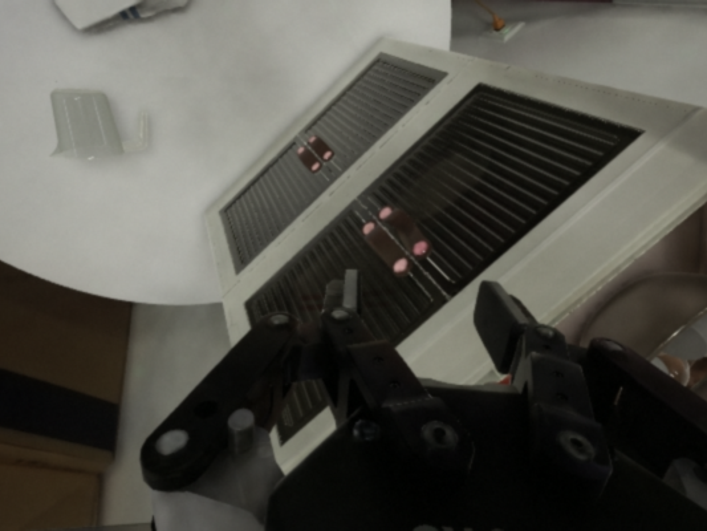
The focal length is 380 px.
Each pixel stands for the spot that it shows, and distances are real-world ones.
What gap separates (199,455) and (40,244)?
769 mm

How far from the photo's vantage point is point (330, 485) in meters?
0.068

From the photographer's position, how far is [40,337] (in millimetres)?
1062

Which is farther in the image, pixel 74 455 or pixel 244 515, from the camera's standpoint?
pixel 74 455

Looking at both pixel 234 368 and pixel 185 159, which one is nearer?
pixel 234 368

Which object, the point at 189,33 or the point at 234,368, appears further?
the point at 189,33

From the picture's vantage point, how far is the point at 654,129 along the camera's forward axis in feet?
0.935

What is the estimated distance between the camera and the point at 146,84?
1.909ft

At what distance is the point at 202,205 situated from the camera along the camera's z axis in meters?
0.715

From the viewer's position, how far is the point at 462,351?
28.2 centimetres

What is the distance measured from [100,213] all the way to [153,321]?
76.2 centimetres

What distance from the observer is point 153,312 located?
4.442 ft

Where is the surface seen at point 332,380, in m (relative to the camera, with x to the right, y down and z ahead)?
(-0.007, 0.037, 0.121)

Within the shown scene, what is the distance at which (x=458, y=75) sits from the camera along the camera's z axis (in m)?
0.473

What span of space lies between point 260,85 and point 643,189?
0.578m

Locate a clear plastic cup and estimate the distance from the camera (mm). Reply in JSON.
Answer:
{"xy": [101, 134], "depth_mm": 538}

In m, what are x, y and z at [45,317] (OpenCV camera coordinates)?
(-0.904, 0.154, 1.123)

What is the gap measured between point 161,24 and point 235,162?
224mm
